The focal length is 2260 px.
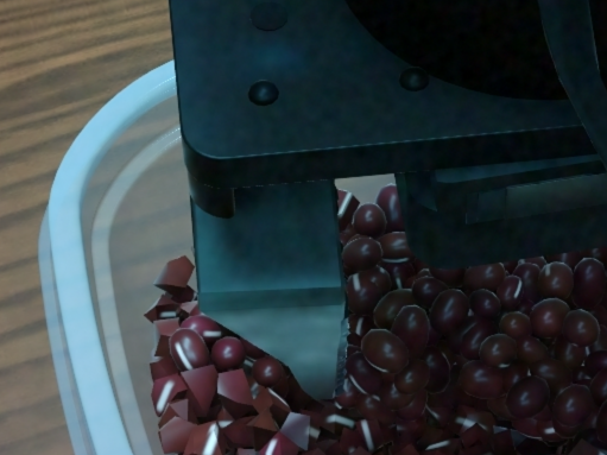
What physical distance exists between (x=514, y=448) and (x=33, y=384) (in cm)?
10.5

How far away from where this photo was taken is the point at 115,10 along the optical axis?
52.6 centimetres

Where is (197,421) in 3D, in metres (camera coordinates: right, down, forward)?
(-0.019, 0.035, 0.408)

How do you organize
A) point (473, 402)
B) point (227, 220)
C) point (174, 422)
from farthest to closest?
1. point (473, 402)
2. point (174, 422)
3. point (227, 220)

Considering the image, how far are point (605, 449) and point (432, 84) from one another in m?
0.130

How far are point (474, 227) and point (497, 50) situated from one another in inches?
1.09

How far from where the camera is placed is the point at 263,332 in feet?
1.074

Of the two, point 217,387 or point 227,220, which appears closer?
point 227,220

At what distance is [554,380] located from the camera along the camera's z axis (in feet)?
1.347

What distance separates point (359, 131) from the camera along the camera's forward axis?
0.948 feet

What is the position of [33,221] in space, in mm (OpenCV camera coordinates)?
(-59, -1, 491)

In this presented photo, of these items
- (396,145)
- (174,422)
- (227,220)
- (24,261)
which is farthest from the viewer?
(24,261)

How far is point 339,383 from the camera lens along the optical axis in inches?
14.37

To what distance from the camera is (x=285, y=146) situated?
0.288 m

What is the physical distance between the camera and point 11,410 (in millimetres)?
463

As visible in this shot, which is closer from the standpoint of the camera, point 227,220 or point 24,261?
point 227,220

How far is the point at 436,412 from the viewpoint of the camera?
42.9 centimetres

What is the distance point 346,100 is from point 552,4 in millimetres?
39

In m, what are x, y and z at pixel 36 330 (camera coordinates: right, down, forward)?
(-0.056, 0.022, 0.474)

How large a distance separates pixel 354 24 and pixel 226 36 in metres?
0.017

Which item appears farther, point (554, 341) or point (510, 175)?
point (554, 341)

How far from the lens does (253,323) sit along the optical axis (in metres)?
0.322

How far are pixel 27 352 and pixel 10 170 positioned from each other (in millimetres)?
49
